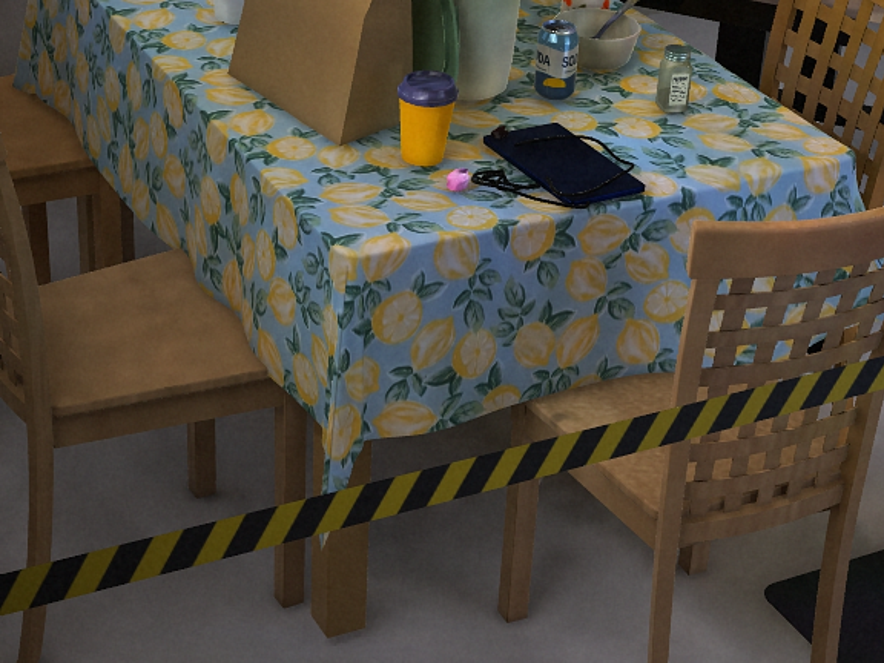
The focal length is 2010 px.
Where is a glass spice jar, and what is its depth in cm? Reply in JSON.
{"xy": [672, 83], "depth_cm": 317.8}
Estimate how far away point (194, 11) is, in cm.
340.5
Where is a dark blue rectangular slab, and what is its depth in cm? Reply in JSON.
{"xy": [557, 157], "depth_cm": 299.5}
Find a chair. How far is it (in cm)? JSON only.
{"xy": [768, 250], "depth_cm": 248.8}
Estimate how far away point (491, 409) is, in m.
2.94
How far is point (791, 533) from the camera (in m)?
3.53
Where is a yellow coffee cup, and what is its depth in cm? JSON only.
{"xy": [415, 129], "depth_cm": 291.8}
